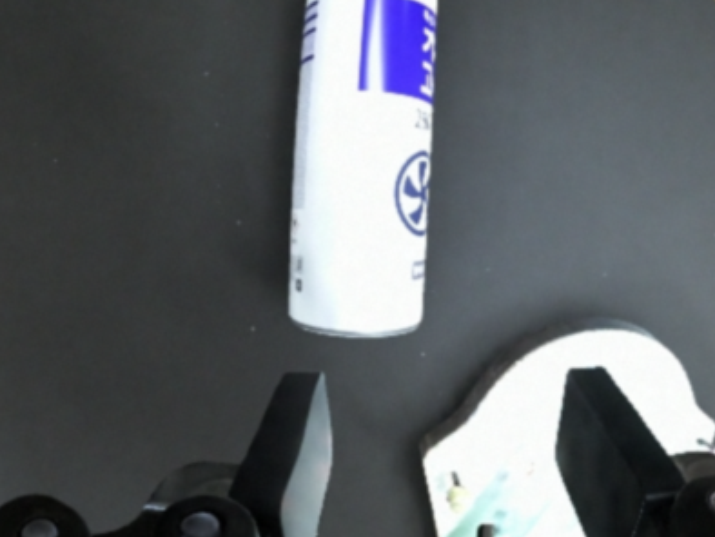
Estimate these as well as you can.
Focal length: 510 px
So how far is the spot at (392, 136) from the white can at (352, 39), in inches?
roughly 1.7 inches
Is the spot at (109, 251) set back farther from the camera than the white can at (352, 39)?
yes
Has the spot at (392, 136) got more than 5 inches of space between it and the camera?
yes
What is the depth value of the spot at (465, 385), in inches?
roughly 10.5 inches
is the spot at (396, 126) nearer to camera compared to the spot at (528, 434)
yes
Any idea how far the spot at (254, 57) is from the spot at (396, 126), in inches?
roughly 4.0 inches
Depth to the spot at (29, 158), please. Answer in inches.
roughly 9.9 inches
Depth estimate for the spot at (254, 57), please. Answer in inches.
roughly 9.7 inches
